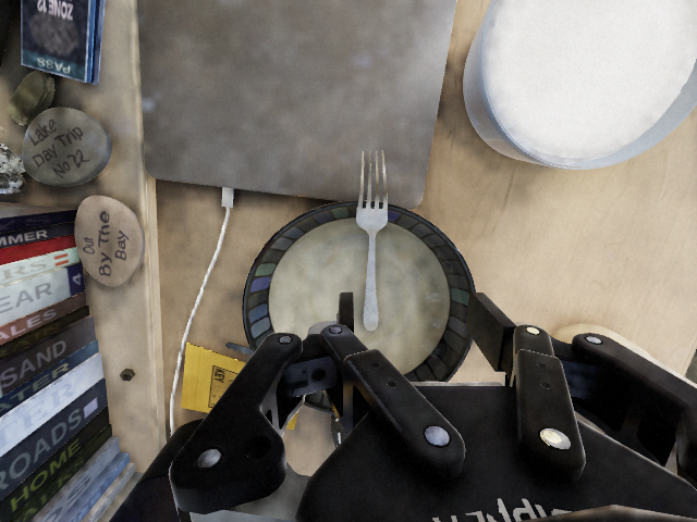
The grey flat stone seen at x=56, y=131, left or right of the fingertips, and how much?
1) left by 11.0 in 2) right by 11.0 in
1
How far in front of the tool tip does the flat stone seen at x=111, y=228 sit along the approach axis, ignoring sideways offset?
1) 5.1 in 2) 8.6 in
1
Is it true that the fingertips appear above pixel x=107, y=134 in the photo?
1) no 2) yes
1
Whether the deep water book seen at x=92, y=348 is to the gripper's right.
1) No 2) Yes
1
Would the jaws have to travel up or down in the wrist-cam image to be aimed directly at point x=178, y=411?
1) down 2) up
1
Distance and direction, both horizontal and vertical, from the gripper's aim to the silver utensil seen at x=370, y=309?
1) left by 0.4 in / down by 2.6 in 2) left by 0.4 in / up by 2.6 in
1
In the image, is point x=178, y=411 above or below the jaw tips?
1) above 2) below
2
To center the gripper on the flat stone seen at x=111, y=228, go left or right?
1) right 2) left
2
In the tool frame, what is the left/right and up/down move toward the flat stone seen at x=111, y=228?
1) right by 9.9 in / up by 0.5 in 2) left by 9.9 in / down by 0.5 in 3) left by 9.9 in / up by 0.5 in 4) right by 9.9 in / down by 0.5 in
3
